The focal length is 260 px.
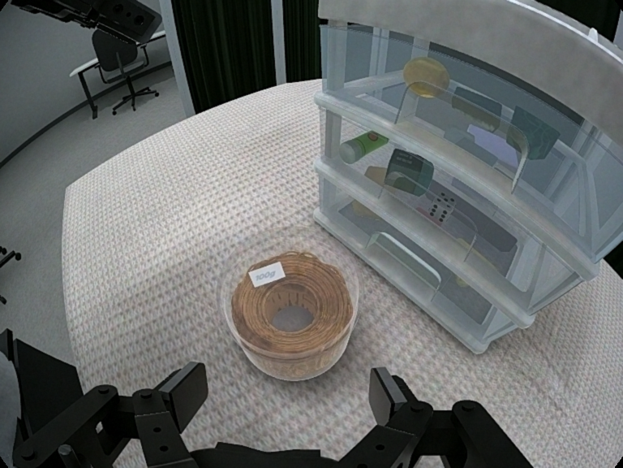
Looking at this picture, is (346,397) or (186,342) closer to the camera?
(346,397)

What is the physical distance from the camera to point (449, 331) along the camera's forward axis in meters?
0.189

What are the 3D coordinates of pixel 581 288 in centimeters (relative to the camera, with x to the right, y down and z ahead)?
(34.1, 6.9, 20.2)

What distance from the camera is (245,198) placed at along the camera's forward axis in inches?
11.45

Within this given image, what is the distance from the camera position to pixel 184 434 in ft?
0.463

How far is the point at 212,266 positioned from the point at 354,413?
0.176 m

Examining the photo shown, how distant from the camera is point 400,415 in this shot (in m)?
0.071

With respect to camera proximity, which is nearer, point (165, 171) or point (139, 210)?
point (139, 210)

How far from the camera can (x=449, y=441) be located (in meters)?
0.063

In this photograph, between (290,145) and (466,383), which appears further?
(290,145)

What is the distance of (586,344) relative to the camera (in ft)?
0.522

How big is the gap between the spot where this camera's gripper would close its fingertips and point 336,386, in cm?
6.6

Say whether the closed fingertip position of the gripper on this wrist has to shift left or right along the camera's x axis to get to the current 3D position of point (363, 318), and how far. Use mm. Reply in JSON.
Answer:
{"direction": "right", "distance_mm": 55}

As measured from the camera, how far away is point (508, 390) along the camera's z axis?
6.01 inches

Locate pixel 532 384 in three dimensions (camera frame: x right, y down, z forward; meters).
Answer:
(0.200, 0.136, 0.150)

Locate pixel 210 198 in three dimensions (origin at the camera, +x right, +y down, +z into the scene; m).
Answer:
(-0.118, -0.041, 0.292)

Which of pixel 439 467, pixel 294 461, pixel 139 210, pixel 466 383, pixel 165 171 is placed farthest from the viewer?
pixel 165 171

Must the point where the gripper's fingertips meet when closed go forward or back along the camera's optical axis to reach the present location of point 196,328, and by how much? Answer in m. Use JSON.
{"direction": "forward", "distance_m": 0.073}

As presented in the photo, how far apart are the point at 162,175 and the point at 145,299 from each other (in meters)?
0.190

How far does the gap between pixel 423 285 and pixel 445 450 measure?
0.159 meters

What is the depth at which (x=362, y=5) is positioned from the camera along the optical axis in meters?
0.096

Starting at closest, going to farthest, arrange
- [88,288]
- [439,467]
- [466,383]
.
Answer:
[439,467] → [466,383] → [88,288]

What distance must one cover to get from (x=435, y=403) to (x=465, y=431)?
5.12 inches

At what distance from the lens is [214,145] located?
0.366 metres

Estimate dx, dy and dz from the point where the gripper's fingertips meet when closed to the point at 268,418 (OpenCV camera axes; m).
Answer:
(-0.018, 0.055, 0.032)

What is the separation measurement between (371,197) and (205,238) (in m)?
0.170

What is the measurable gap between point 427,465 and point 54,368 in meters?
0.451
